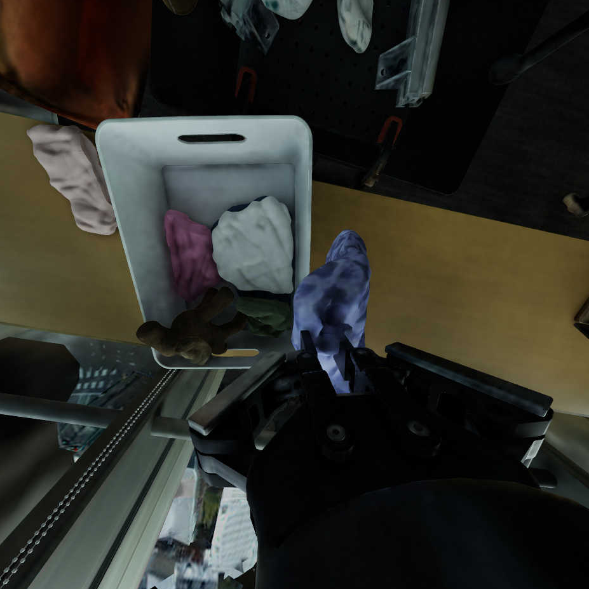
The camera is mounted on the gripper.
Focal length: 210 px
By how much should the gripper move forward to bring its tips level with the white cloth at (250,243)? A rough figure will do. Reply in plain English.
Answer: Looking down the gripper's axis, the fingertips are behind the white cloth at (250,243) by 29 centimetres.
In the wrist image, what vertical offset does the pink cloth at (194,241) have from the end effector's pointing axis? A rough figure will do. Reply in plain English.
Answer: On the wrist cam picture, the pink cloth at (194,241) is away from where the fingers aim, vertically, by 7 centimetres up.
The dark green cloth at (255,312) is on the left or the right of the end effector? Reply in plain English.
Answer: To bring the tool in line with the dark green cloth at (255,312), nudge it left.
sideways and vertical correction to aim the gripper at the white cloth at (250,243)? A rough figure will do. Reply in plain English.
Answer: To center the white cloth at (250,243) on the tool axis, the gripper moves 9 centimetres left and 7 centimetres up.
What's the camera's distance to the brown plush animal? A rough figure will do. Reply in plain English.
Answer: The camera sees the brown plush animal at a depth of 39 centimetres.
The dark green cloth at (255,312) — how far ahead of the fingertips along the approach axis? A rough figure will do. Reply in plain English.
Answer: Moving straight along its axis, the tool tip reaches the level of the dark green cloth at (255,312) after 25 centimetres.
Report the distance the pink cloth at (194,241) lies ahead of the fingertips along the gripper's heading. A rough figure will do. Reply in plain English.
Answer: For the fingertips to be even with the pink cloth at (194,241), the arm must advance 29 centimetres.
